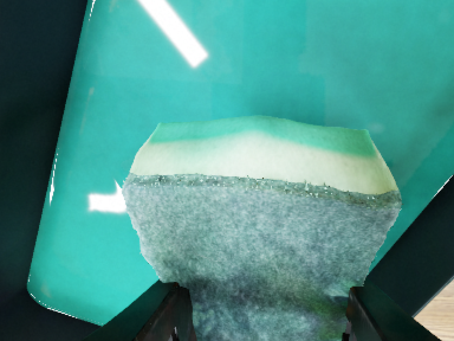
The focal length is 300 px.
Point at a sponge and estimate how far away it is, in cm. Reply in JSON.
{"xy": [233, 190], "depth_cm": 5.6}
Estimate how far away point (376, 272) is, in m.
0.160
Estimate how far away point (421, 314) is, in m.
0.195
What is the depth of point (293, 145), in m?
0.066
